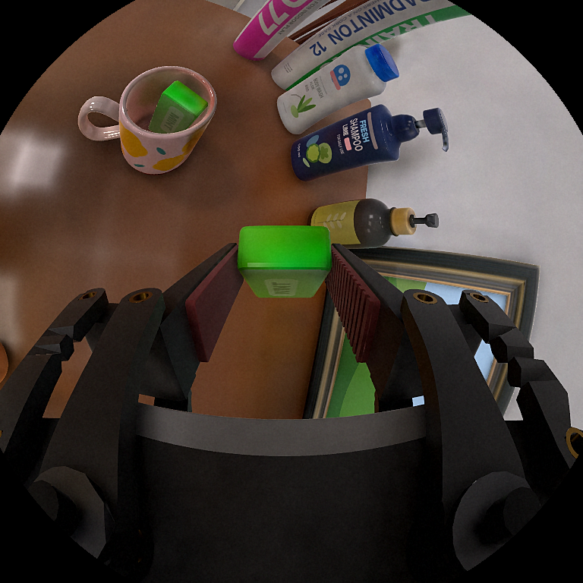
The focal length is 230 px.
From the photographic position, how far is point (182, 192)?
25.0 cm

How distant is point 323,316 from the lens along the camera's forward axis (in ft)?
1.37

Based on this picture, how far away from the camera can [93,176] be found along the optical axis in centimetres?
17.5

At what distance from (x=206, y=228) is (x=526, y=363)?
12.31 inches

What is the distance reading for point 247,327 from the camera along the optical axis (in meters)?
0.34

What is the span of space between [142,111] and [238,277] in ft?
0.87

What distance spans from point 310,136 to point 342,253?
11.45 inches

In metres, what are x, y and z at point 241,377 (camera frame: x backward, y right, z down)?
(-0.342, -0.081, 0.138)

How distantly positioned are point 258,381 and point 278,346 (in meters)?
0.07

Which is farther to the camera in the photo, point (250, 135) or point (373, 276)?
point (250, 135)

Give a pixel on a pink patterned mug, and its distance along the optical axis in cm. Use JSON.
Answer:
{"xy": [134, 134], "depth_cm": 13.1}

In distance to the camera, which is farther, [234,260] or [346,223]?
[346,223]

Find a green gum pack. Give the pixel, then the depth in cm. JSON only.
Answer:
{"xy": [297, 260], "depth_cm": 10.4}

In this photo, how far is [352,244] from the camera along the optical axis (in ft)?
1.06

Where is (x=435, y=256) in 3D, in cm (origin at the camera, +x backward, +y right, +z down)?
(-28.5, 21.0, -5.1)

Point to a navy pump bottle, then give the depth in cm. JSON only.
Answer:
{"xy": [329, 154], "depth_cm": 27.4}

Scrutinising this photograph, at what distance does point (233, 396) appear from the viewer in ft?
1.11

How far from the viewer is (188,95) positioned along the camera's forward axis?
0.14m

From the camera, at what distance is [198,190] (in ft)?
0.86

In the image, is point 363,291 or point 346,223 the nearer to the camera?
point 363,291

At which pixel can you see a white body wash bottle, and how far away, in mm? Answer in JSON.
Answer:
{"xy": [377, 67], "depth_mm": 162}
